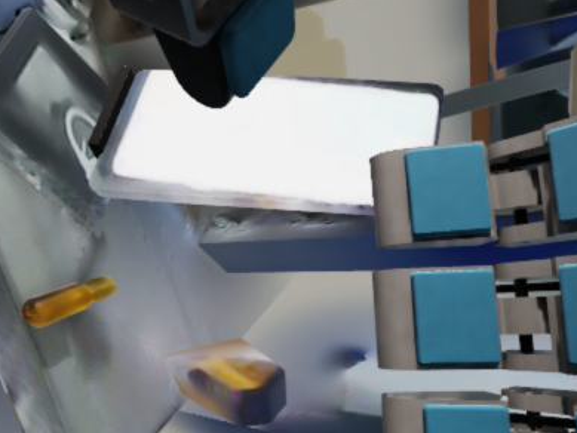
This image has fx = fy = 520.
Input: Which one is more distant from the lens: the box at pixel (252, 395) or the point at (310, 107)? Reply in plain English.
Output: The box at pixel (252, 395) is the farther one.
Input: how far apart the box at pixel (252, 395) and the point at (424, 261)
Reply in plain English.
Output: My estimate is 145 millimetres.
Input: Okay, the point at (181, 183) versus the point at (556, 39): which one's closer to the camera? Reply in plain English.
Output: Going with the point at (181, 183).
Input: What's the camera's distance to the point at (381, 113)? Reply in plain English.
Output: It's roughly 265 millimetres from the lens.
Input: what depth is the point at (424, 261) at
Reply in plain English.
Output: It's about 358 millimetres away.
